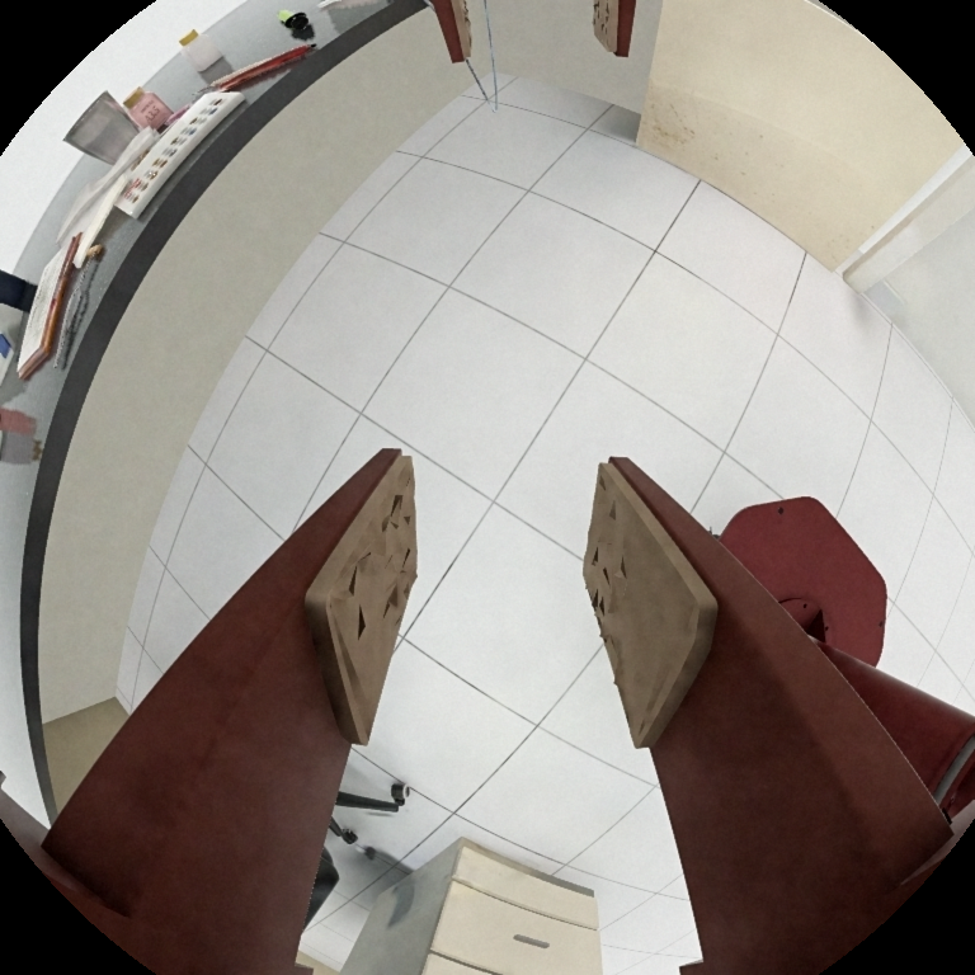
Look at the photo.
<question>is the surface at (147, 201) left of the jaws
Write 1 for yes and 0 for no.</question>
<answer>1</answer>
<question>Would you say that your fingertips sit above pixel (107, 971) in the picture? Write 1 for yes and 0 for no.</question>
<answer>1</answer>
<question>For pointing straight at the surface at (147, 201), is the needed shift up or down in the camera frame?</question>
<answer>up</answer>
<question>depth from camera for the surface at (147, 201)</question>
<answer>about 20.2 cm</answer>
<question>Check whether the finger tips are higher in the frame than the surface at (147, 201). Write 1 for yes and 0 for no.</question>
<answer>0</answer>
